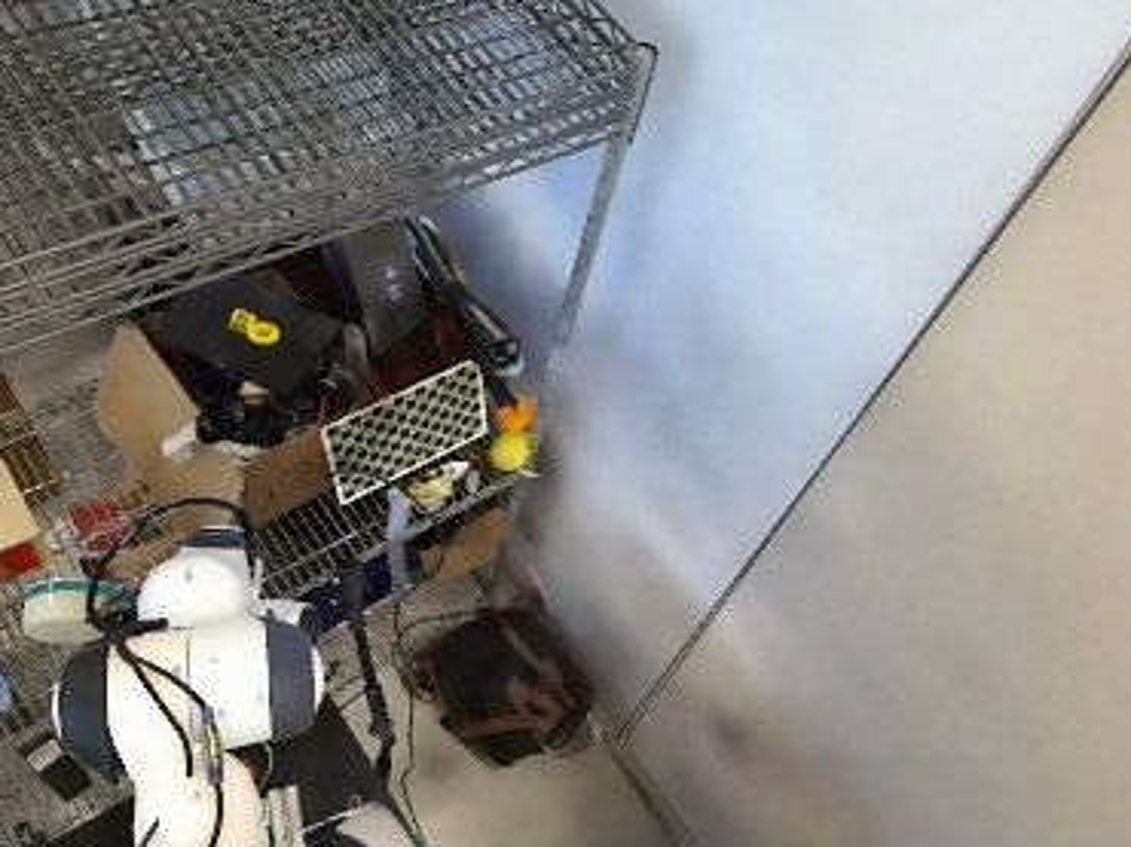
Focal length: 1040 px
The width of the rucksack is 0.33 m.
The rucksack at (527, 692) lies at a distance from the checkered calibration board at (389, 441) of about 0.76 m.
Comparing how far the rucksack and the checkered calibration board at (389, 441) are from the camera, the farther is the rucksack.
